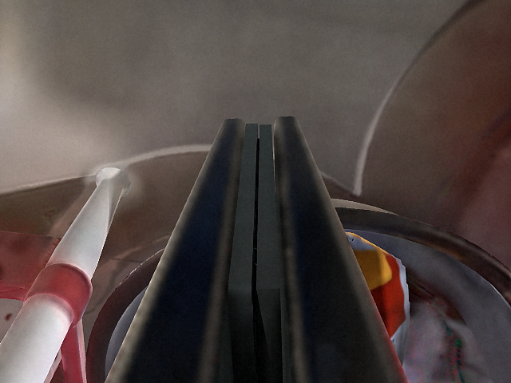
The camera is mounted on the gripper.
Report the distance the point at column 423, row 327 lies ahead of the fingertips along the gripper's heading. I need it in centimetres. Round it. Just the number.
26
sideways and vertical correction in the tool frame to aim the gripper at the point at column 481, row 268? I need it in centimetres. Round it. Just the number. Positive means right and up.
(12, -11)
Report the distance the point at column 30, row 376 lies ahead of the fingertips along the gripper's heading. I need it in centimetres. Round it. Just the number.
9
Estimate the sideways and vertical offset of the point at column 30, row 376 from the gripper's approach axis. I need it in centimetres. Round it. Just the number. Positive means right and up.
(-10, -13)
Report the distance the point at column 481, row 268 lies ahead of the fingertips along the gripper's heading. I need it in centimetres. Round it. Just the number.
15
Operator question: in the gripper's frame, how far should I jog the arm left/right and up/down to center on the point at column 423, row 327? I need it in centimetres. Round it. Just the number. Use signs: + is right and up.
(13, -24)
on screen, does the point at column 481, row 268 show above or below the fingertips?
below
